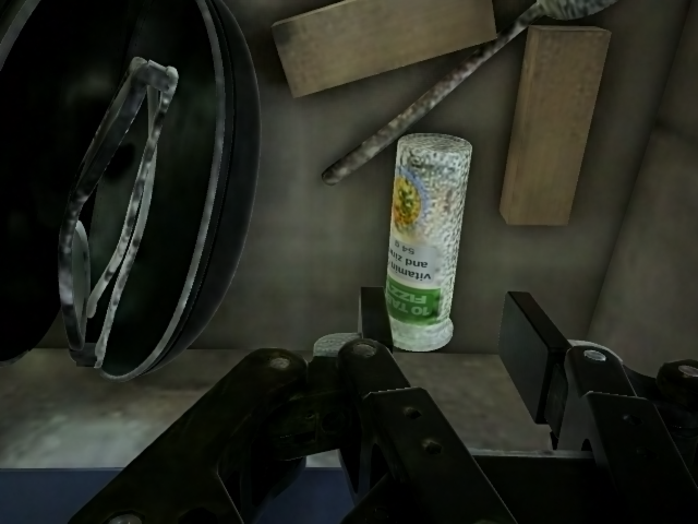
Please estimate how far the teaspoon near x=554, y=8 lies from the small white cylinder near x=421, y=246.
98 mm

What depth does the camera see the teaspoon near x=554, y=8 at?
202 mm

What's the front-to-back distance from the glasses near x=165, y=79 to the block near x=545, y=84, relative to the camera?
29 mm

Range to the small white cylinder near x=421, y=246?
219 mm

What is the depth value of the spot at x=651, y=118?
227 mm

